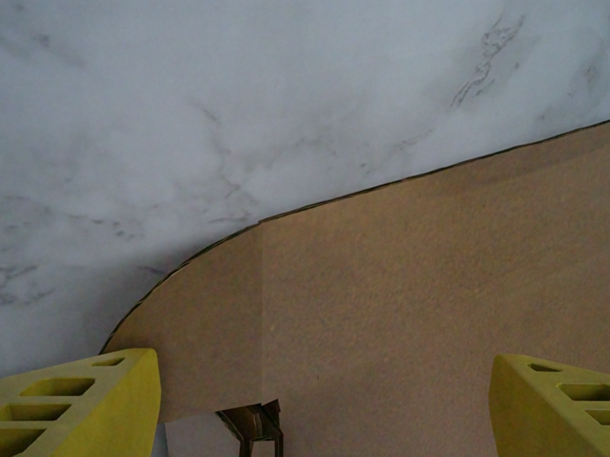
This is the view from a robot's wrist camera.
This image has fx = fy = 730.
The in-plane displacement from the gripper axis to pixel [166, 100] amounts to 4.0 centimeters to the left and 4.1 centimeters up.
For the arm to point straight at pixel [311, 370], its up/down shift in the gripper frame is 1.6 centimeters down.
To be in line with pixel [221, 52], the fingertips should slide 2.7 centimeters to the left.
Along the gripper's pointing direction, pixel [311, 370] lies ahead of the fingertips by 1.9 centimeters.
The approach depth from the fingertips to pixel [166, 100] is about 5.7 centimeters.
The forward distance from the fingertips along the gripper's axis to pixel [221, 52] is 6.8 centimeters.
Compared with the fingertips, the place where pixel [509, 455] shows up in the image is lower.
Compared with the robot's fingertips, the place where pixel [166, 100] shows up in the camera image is higher.
